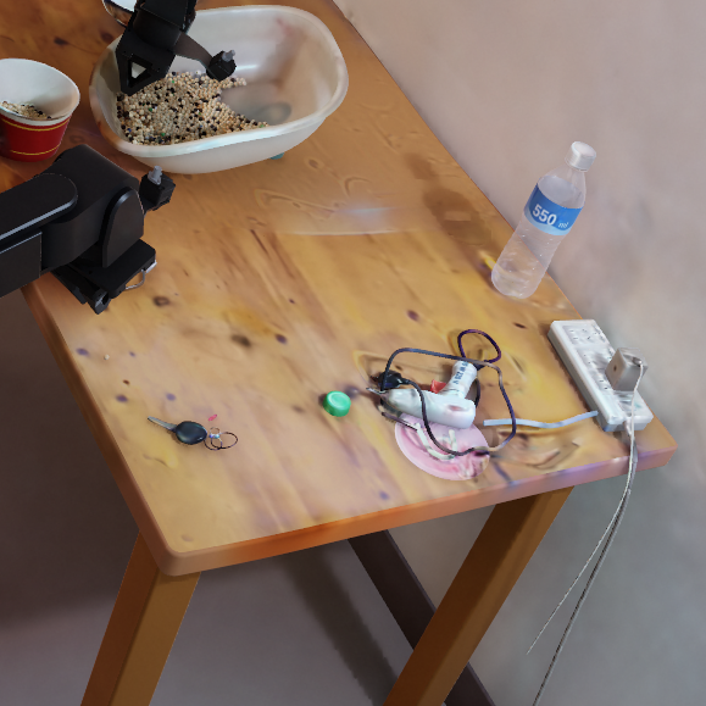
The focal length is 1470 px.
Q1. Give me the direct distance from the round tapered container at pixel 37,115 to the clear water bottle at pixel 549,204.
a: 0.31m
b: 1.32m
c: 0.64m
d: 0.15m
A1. c: 0.64m

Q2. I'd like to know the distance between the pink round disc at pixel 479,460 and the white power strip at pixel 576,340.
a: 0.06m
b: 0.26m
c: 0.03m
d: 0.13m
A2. b: 0.26m

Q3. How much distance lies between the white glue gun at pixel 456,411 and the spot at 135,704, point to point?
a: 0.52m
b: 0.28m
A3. a: 0.52m

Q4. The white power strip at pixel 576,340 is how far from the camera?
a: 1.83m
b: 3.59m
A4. a: 1.83m

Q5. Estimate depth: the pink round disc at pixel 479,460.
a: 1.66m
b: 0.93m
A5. a: 1.66m

